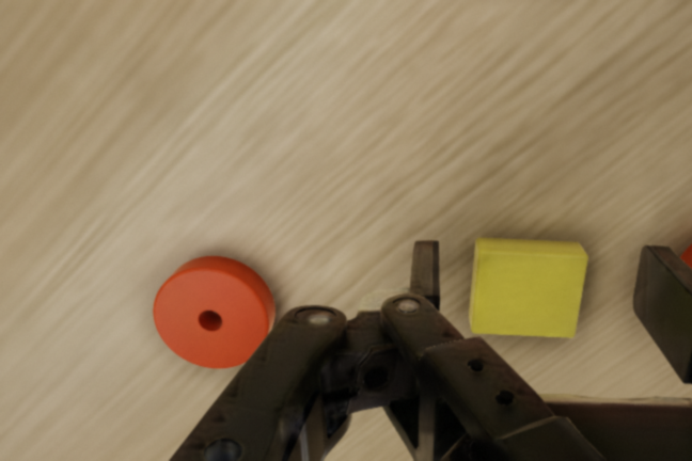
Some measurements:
Tell me if the tool tip is pointed at the spot at pixel 440,74 with no more than 4 cm of miss. Yes or no?
=> No
The gripper must shift which way to line up with the spot at pixel 604,331, left or right?
=> Right
So is the spot at pixel 599,196 left of the fingers, or right of them?
=> Right
How far forward until the jaws are level with the spot at pixel 604,331?
=> 0.7 cm
Determine the axial distance between the fingertips and the spot at pixel 440,74.
=> 0.8 cm
what's the forward distance to the spot at pixel 599,196 from the fingertips along the gripper's pointing direction
=> 0.8 cm
Which way, up or down in its own camera frame, should the end effector shift to point directly at the spot at pixel 604,331?
=> Down
What vertical offset, in the gripper frame, lies between the spot at pixel 599,196 and the gripper's approach axis?
=> Up 2.0 cm
